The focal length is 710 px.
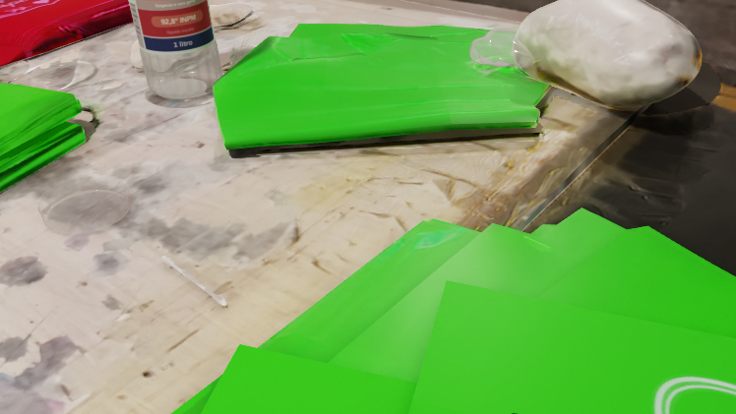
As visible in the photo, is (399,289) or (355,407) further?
(399,289)

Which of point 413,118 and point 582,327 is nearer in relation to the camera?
point 582,327

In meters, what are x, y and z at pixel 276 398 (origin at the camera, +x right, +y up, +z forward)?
(-0.051, -0.107, 0.395)

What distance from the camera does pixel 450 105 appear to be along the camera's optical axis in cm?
67.6

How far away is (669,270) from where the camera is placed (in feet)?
1.652

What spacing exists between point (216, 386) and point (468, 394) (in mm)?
142

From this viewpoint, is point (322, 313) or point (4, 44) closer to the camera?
point (322, 313)

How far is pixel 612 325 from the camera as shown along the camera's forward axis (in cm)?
45.2

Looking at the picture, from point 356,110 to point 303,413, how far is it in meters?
0.365

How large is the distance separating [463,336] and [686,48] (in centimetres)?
38.3

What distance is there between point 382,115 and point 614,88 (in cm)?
21.9

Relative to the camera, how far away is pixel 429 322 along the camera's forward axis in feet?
1.483

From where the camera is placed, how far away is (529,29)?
735mm

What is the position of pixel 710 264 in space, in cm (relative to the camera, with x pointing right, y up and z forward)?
(24.8, -4.1, 51.2)

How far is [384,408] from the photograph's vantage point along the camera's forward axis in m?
0.392

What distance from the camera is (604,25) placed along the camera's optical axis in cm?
67.5

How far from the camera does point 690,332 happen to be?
450 mm

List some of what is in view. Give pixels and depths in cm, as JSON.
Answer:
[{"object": "clear round lid", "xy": [92, 207], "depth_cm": 58.6}, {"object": "green bag", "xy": [409, 82], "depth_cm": 74.4}]
